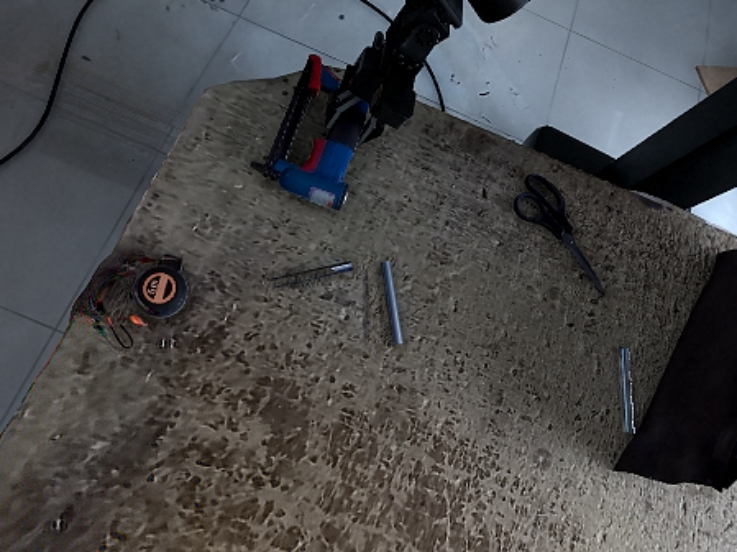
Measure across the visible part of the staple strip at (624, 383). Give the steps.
True span ~ 11.9 cm
Edge pixels: (622, 348), (628, 431)
Apparent span = sqrt((628 - 622)**2 + (431 - 348)**2) = 83 px
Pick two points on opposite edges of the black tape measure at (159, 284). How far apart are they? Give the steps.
True span ~ 6.5 cm
Edge pixels: (147, 269), (180, 309)
Apparent span = sqrt((180 - 147)**2 + (309 - 269)**2) = 52 px
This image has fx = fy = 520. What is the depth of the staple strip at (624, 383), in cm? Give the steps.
Distance = focal length * true span / apparent span = 520 * 11.9 / 83 = 74.6 cm
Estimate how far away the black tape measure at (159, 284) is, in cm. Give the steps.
Distance = focal length * true span / apparent span = 520 * 6.5 / 52 = 65.0 cm
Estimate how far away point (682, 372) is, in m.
0.759
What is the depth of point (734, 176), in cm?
116.6
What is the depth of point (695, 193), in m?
1.264
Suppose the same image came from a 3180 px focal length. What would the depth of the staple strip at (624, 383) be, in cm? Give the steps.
Distance = focal length * true span / apparent span = 3180 * 11.9 / 83 = 455.9 cm
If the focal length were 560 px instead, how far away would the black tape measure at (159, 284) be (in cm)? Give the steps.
Distance = focal length * true span / apparent span = 560 * 6.5 / 52 = 70.0 cm
